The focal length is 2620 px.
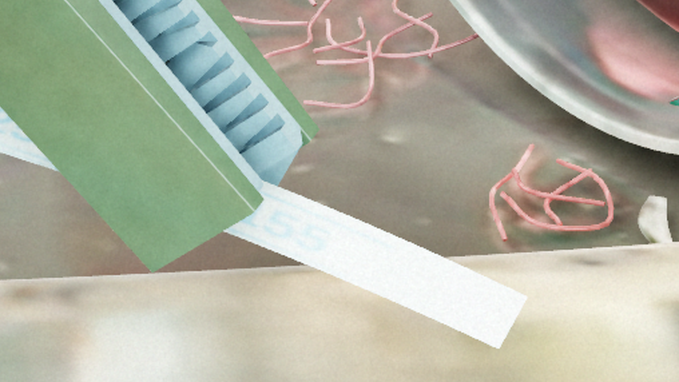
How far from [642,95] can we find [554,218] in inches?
1.55

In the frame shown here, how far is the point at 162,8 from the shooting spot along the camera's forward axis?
0.388 metres

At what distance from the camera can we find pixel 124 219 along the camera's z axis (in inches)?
15.29

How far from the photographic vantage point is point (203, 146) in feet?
1.232

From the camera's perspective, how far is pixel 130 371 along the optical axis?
42.7 centimetres

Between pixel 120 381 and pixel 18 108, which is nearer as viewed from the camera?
pixel 18 108

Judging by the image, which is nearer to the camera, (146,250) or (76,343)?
(146,250)

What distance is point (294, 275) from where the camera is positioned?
0.440m

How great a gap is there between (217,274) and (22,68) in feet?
0.250

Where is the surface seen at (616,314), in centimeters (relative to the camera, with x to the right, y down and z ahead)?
(4.6, 2.0, 43.1)

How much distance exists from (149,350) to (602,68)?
15.6cm

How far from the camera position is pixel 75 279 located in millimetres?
444

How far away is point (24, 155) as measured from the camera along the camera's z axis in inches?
15.73

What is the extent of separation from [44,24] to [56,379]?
0.254 ft

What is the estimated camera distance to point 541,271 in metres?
0.437

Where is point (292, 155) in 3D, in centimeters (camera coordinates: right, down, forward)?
(-0.7, -0.5, 39.3)
